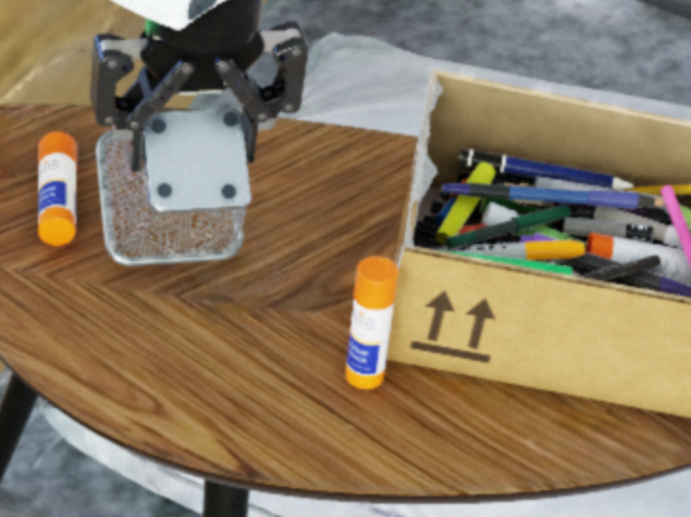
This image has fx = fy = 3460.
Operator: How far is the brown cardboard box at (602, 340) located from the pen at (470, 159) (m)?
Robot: Approximately 0.21m.
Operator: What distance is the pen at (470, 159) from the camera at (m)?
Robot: Maybe 2.48m.
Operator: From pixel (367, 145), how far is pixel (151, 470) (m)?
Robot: That's roughly 0.43m.
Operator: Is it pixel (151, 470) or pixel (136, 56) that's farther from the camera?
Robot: Pixel (151, 470) is farther.
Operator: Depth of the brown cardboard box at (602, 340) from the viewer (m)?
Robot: It's 2.33m away.
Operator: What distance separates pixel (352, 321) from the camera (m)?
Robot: It's roughly 2.33m from the lens.
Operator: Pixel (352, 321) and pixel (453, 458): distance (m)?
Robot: Approximately 0.12m.
